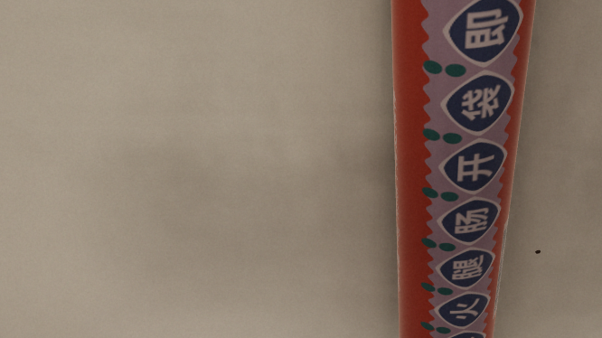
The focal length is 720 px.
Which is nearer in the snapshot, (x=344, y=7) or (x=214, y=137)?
(x=344, y=7)

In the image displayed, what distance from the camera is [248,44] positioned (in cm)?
16.7

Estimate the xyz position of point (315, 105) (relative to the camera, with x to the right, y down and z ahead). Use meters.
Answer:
(0.004, -0.016, 0.179)

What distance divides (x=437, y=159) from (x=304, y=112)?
40 millimetres

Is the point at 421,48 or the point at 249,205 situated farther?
the point at 249,205

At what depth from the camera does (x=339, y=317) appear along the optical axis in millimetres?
238

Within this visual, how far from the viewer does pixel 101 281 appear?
0.741 feet

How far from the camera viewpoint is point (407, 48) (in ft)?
0.462

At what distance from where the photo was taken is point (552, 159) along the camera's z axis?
0.624 feet

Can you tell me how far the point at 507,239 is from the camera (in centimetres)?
21.1

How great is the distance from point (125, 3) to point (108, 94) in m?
0.026

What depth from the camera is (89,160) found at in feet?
0.628

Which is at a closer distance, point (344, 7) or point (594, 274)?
point (344, 7)

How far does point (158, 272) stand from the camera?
223 mm

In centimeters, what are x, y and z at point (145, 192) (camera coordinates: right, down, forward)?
(-4.2, 0.7, 19.9)

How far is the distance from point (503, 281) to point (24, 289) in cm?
15.0

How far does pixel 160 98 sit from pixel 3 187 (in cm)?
5.6

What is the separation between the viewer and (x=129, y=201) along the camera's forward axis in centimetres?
20.2

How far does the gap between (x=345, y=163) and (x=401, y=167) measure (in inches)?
1.12

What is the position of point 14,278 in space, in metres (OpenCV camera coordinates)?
(-0.088, 0.034, 0.225)

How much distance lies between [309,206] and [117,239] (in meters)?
0.058

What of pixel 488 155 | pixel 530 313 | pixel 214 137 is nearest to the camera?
pixel 488 155

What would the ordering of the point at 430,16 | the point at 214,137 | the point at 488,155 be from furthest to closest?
the point at 214,137 → the point at 488,155 → the point at 430,16
